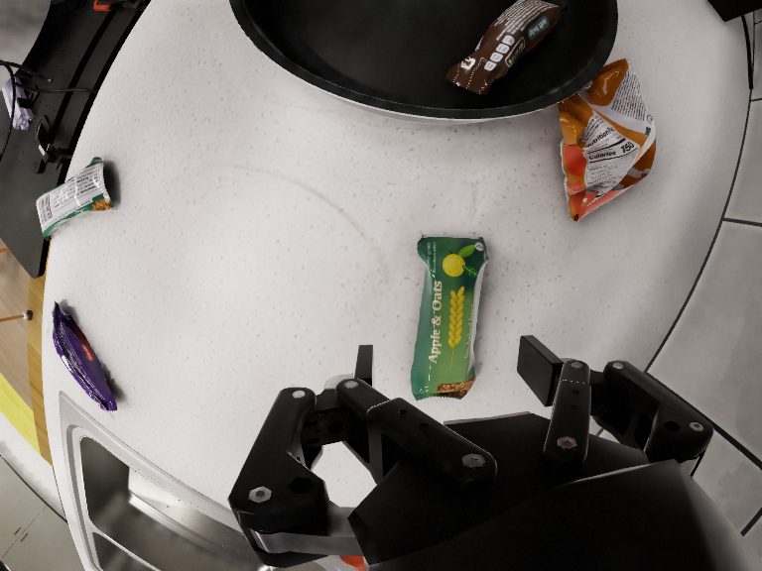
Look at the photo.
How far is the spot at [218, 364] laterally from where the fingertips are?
left 17.5 centimeters
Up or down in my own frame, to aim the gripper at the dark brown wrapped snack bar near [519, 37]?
up
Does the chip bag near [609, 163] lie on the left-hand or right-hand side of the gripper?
right
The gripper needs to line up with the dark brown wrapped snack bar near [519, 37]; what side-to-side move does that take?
right 6.2 centimeters
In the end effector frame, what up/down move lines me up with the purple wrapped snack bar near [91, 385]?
down 8.5 centimeters
